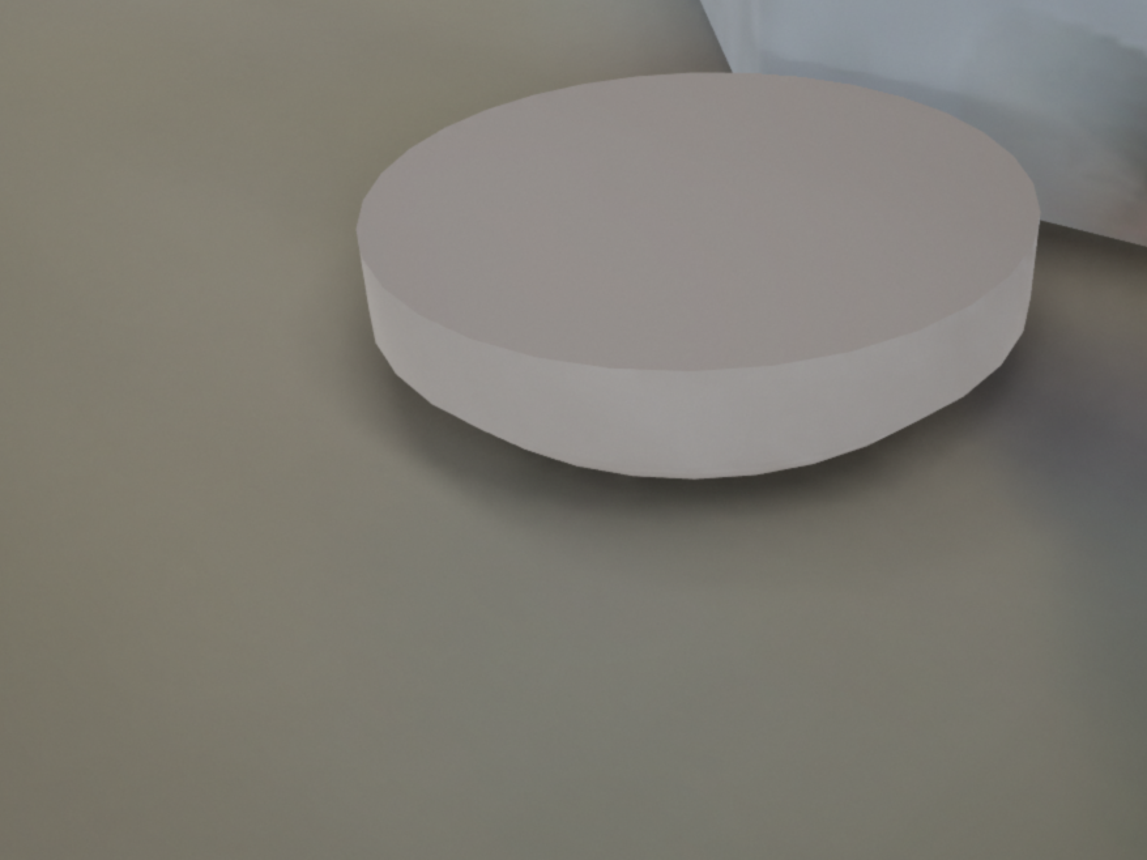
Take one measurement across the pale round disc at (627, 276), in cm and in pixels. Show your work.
Physical size: about 6.5 cm
Endpoints: (363, 276), (1033, 276)
Apparent size = 1033 - 363 = 670 px
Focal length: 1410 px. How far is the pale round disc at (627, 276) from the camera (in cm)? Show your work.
Distance = focal length * physical size / apparent size = 1410 * 6.5 / 670 = 13.7 cm
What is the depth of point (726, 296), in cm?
13.1
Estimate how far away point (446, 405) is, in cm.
13.5
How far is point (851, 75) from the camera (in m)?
0.18
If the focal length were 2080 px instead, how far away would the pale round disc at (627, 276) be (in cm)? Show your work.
Distance = focal length * physical size / apparent size = 2080 * 6.5 / 670 = 20.2 cm
